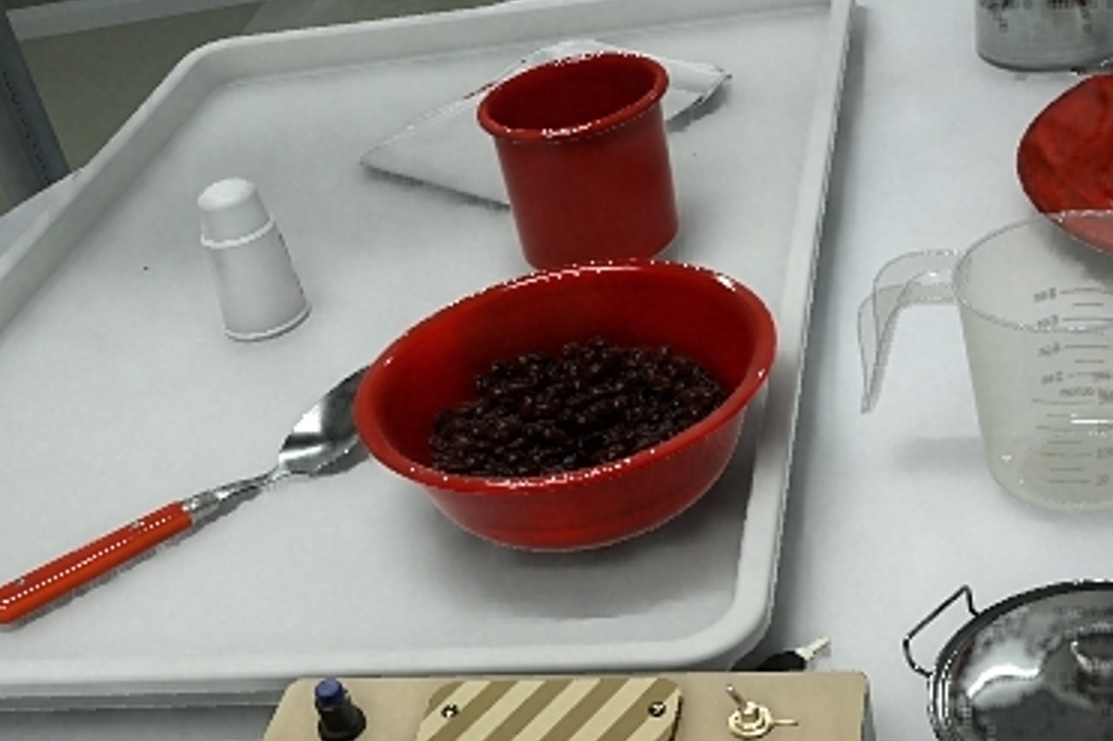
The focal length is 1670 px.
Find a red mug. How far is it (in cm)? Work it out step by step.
Location: (607, 178)
Endpoints: (501, 169), (668, 151)
Apparent size = sqrt((668 - 501)^2 + (169 - 151)^2) = 168 px
Real size: about 8.0 cm
Depth = focal length * real size / apparent size = 1670 * 8.0 / 168 = 79.5 cm
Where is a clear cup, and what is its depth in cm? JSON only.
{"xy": [1096, 346], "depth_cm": 54.5}
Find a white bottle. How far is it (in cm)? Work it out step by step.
Location: (262, 304)
Endpoints: (212, 186), (275, 338)
Apparent size = sqrt((275 - 212)^2 + (338 - 186)^2) = 165 px
Real size: about 7.7 cm
Depth = focal length * real size / apparent size = 1670 * 7.7 / 165 = 77.9 cm
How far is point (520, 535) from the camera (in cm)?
60.7
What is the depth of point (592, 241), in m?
0.79
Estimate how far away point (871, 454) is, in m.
0.66
